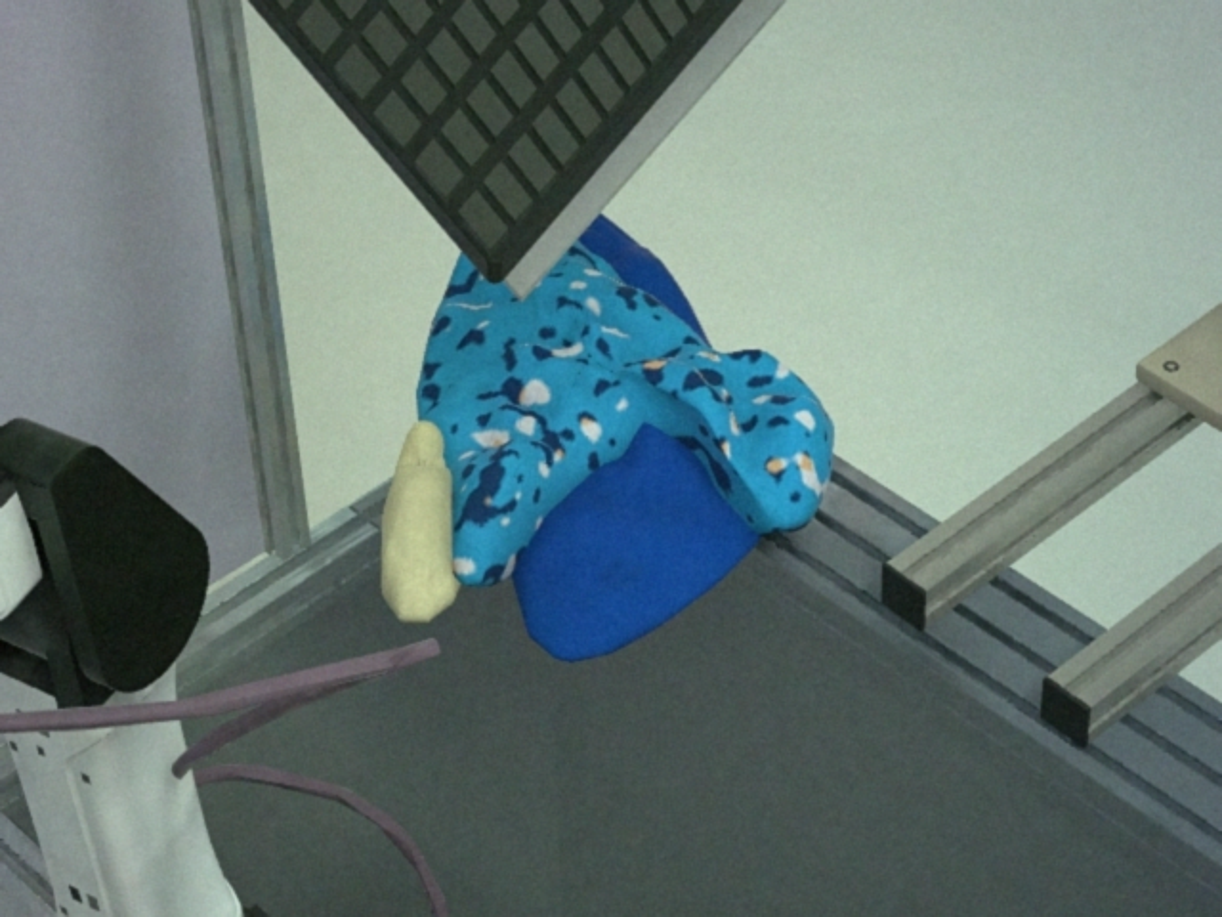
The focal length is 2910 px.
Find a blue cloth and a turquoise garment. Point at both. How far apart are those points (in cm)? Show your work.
Blue cloth: pixel (629, 574), depth ≈ 154.4 cm
Turquoise garment: pixel (539, 426), depth ≈ 158.2 cm
Gap across the image ≈ 9.2 cm
Depth gap = 158.2 − 154.4 = 3.8 cm
Straight-line distance = √(gap across the image² + depth gap²) = √(9.2² + 3.8²) = 10.0 cm
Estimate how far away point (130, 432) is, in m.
1.48
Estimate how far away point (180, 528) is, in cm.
99.7
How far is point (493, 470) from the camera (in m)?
1.53
